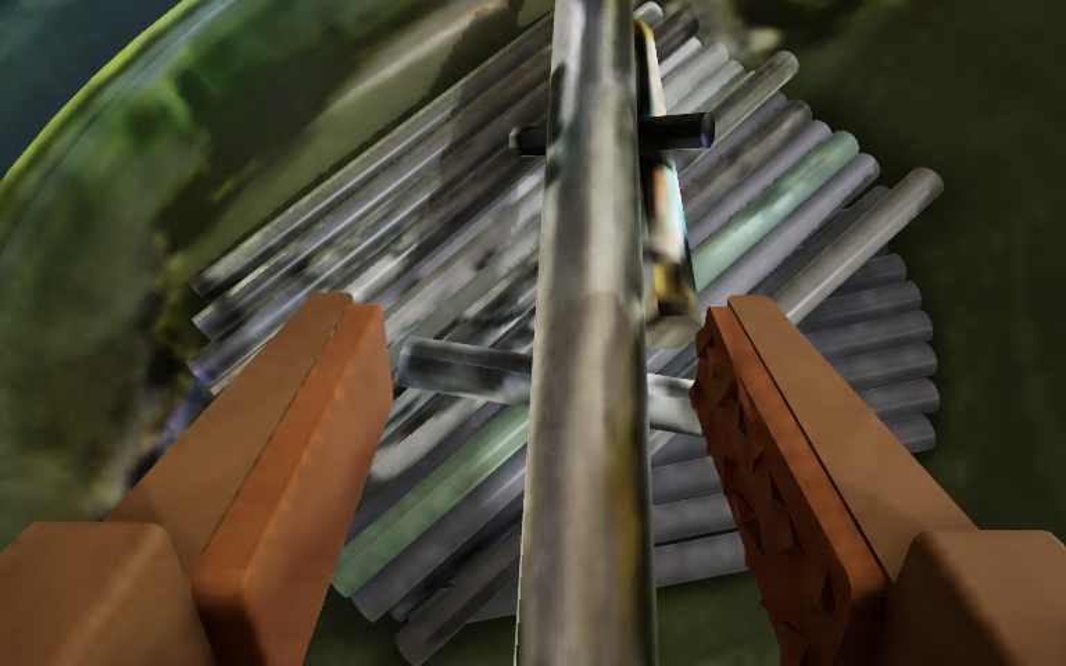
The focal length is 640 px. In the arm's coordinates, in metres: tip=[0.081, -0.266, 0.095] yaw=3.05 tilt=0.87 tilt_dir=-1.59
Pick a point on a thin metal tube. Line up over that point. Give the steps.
Thin metal tube: pixel (912, 193)
Going straight down, the gripper lands at: (547, 385)
Offset right in the picture: about 0.069 m
Offset up in the picture: about 0.049 m
Picture right, in the arm's axes = (cos(yaw), sin(yaw)) = (cos(3.05), sin(3.05)) = (-0.996, 0.091)
Picture up, in the arm's axes = (-sin(yaw), cos(yaw)) = (-0.091, -0.996)
Move = offset right * picture right + offset up * picture up = 0.069 * (-0.996, 0.091) + 0.049 * (-0.091, -0.996) = (-0.073, -0.043) m
New position = tip + move = (0.081, -0.266) + (-0.073, -0.043) = (0.008, -0.309) m
Distance to move = sqrt((-0.073)^2 + (-0.043)^2) = 0.085 m
Already lined up (within 0.02 m)? 0.085 >= 0.02, so no
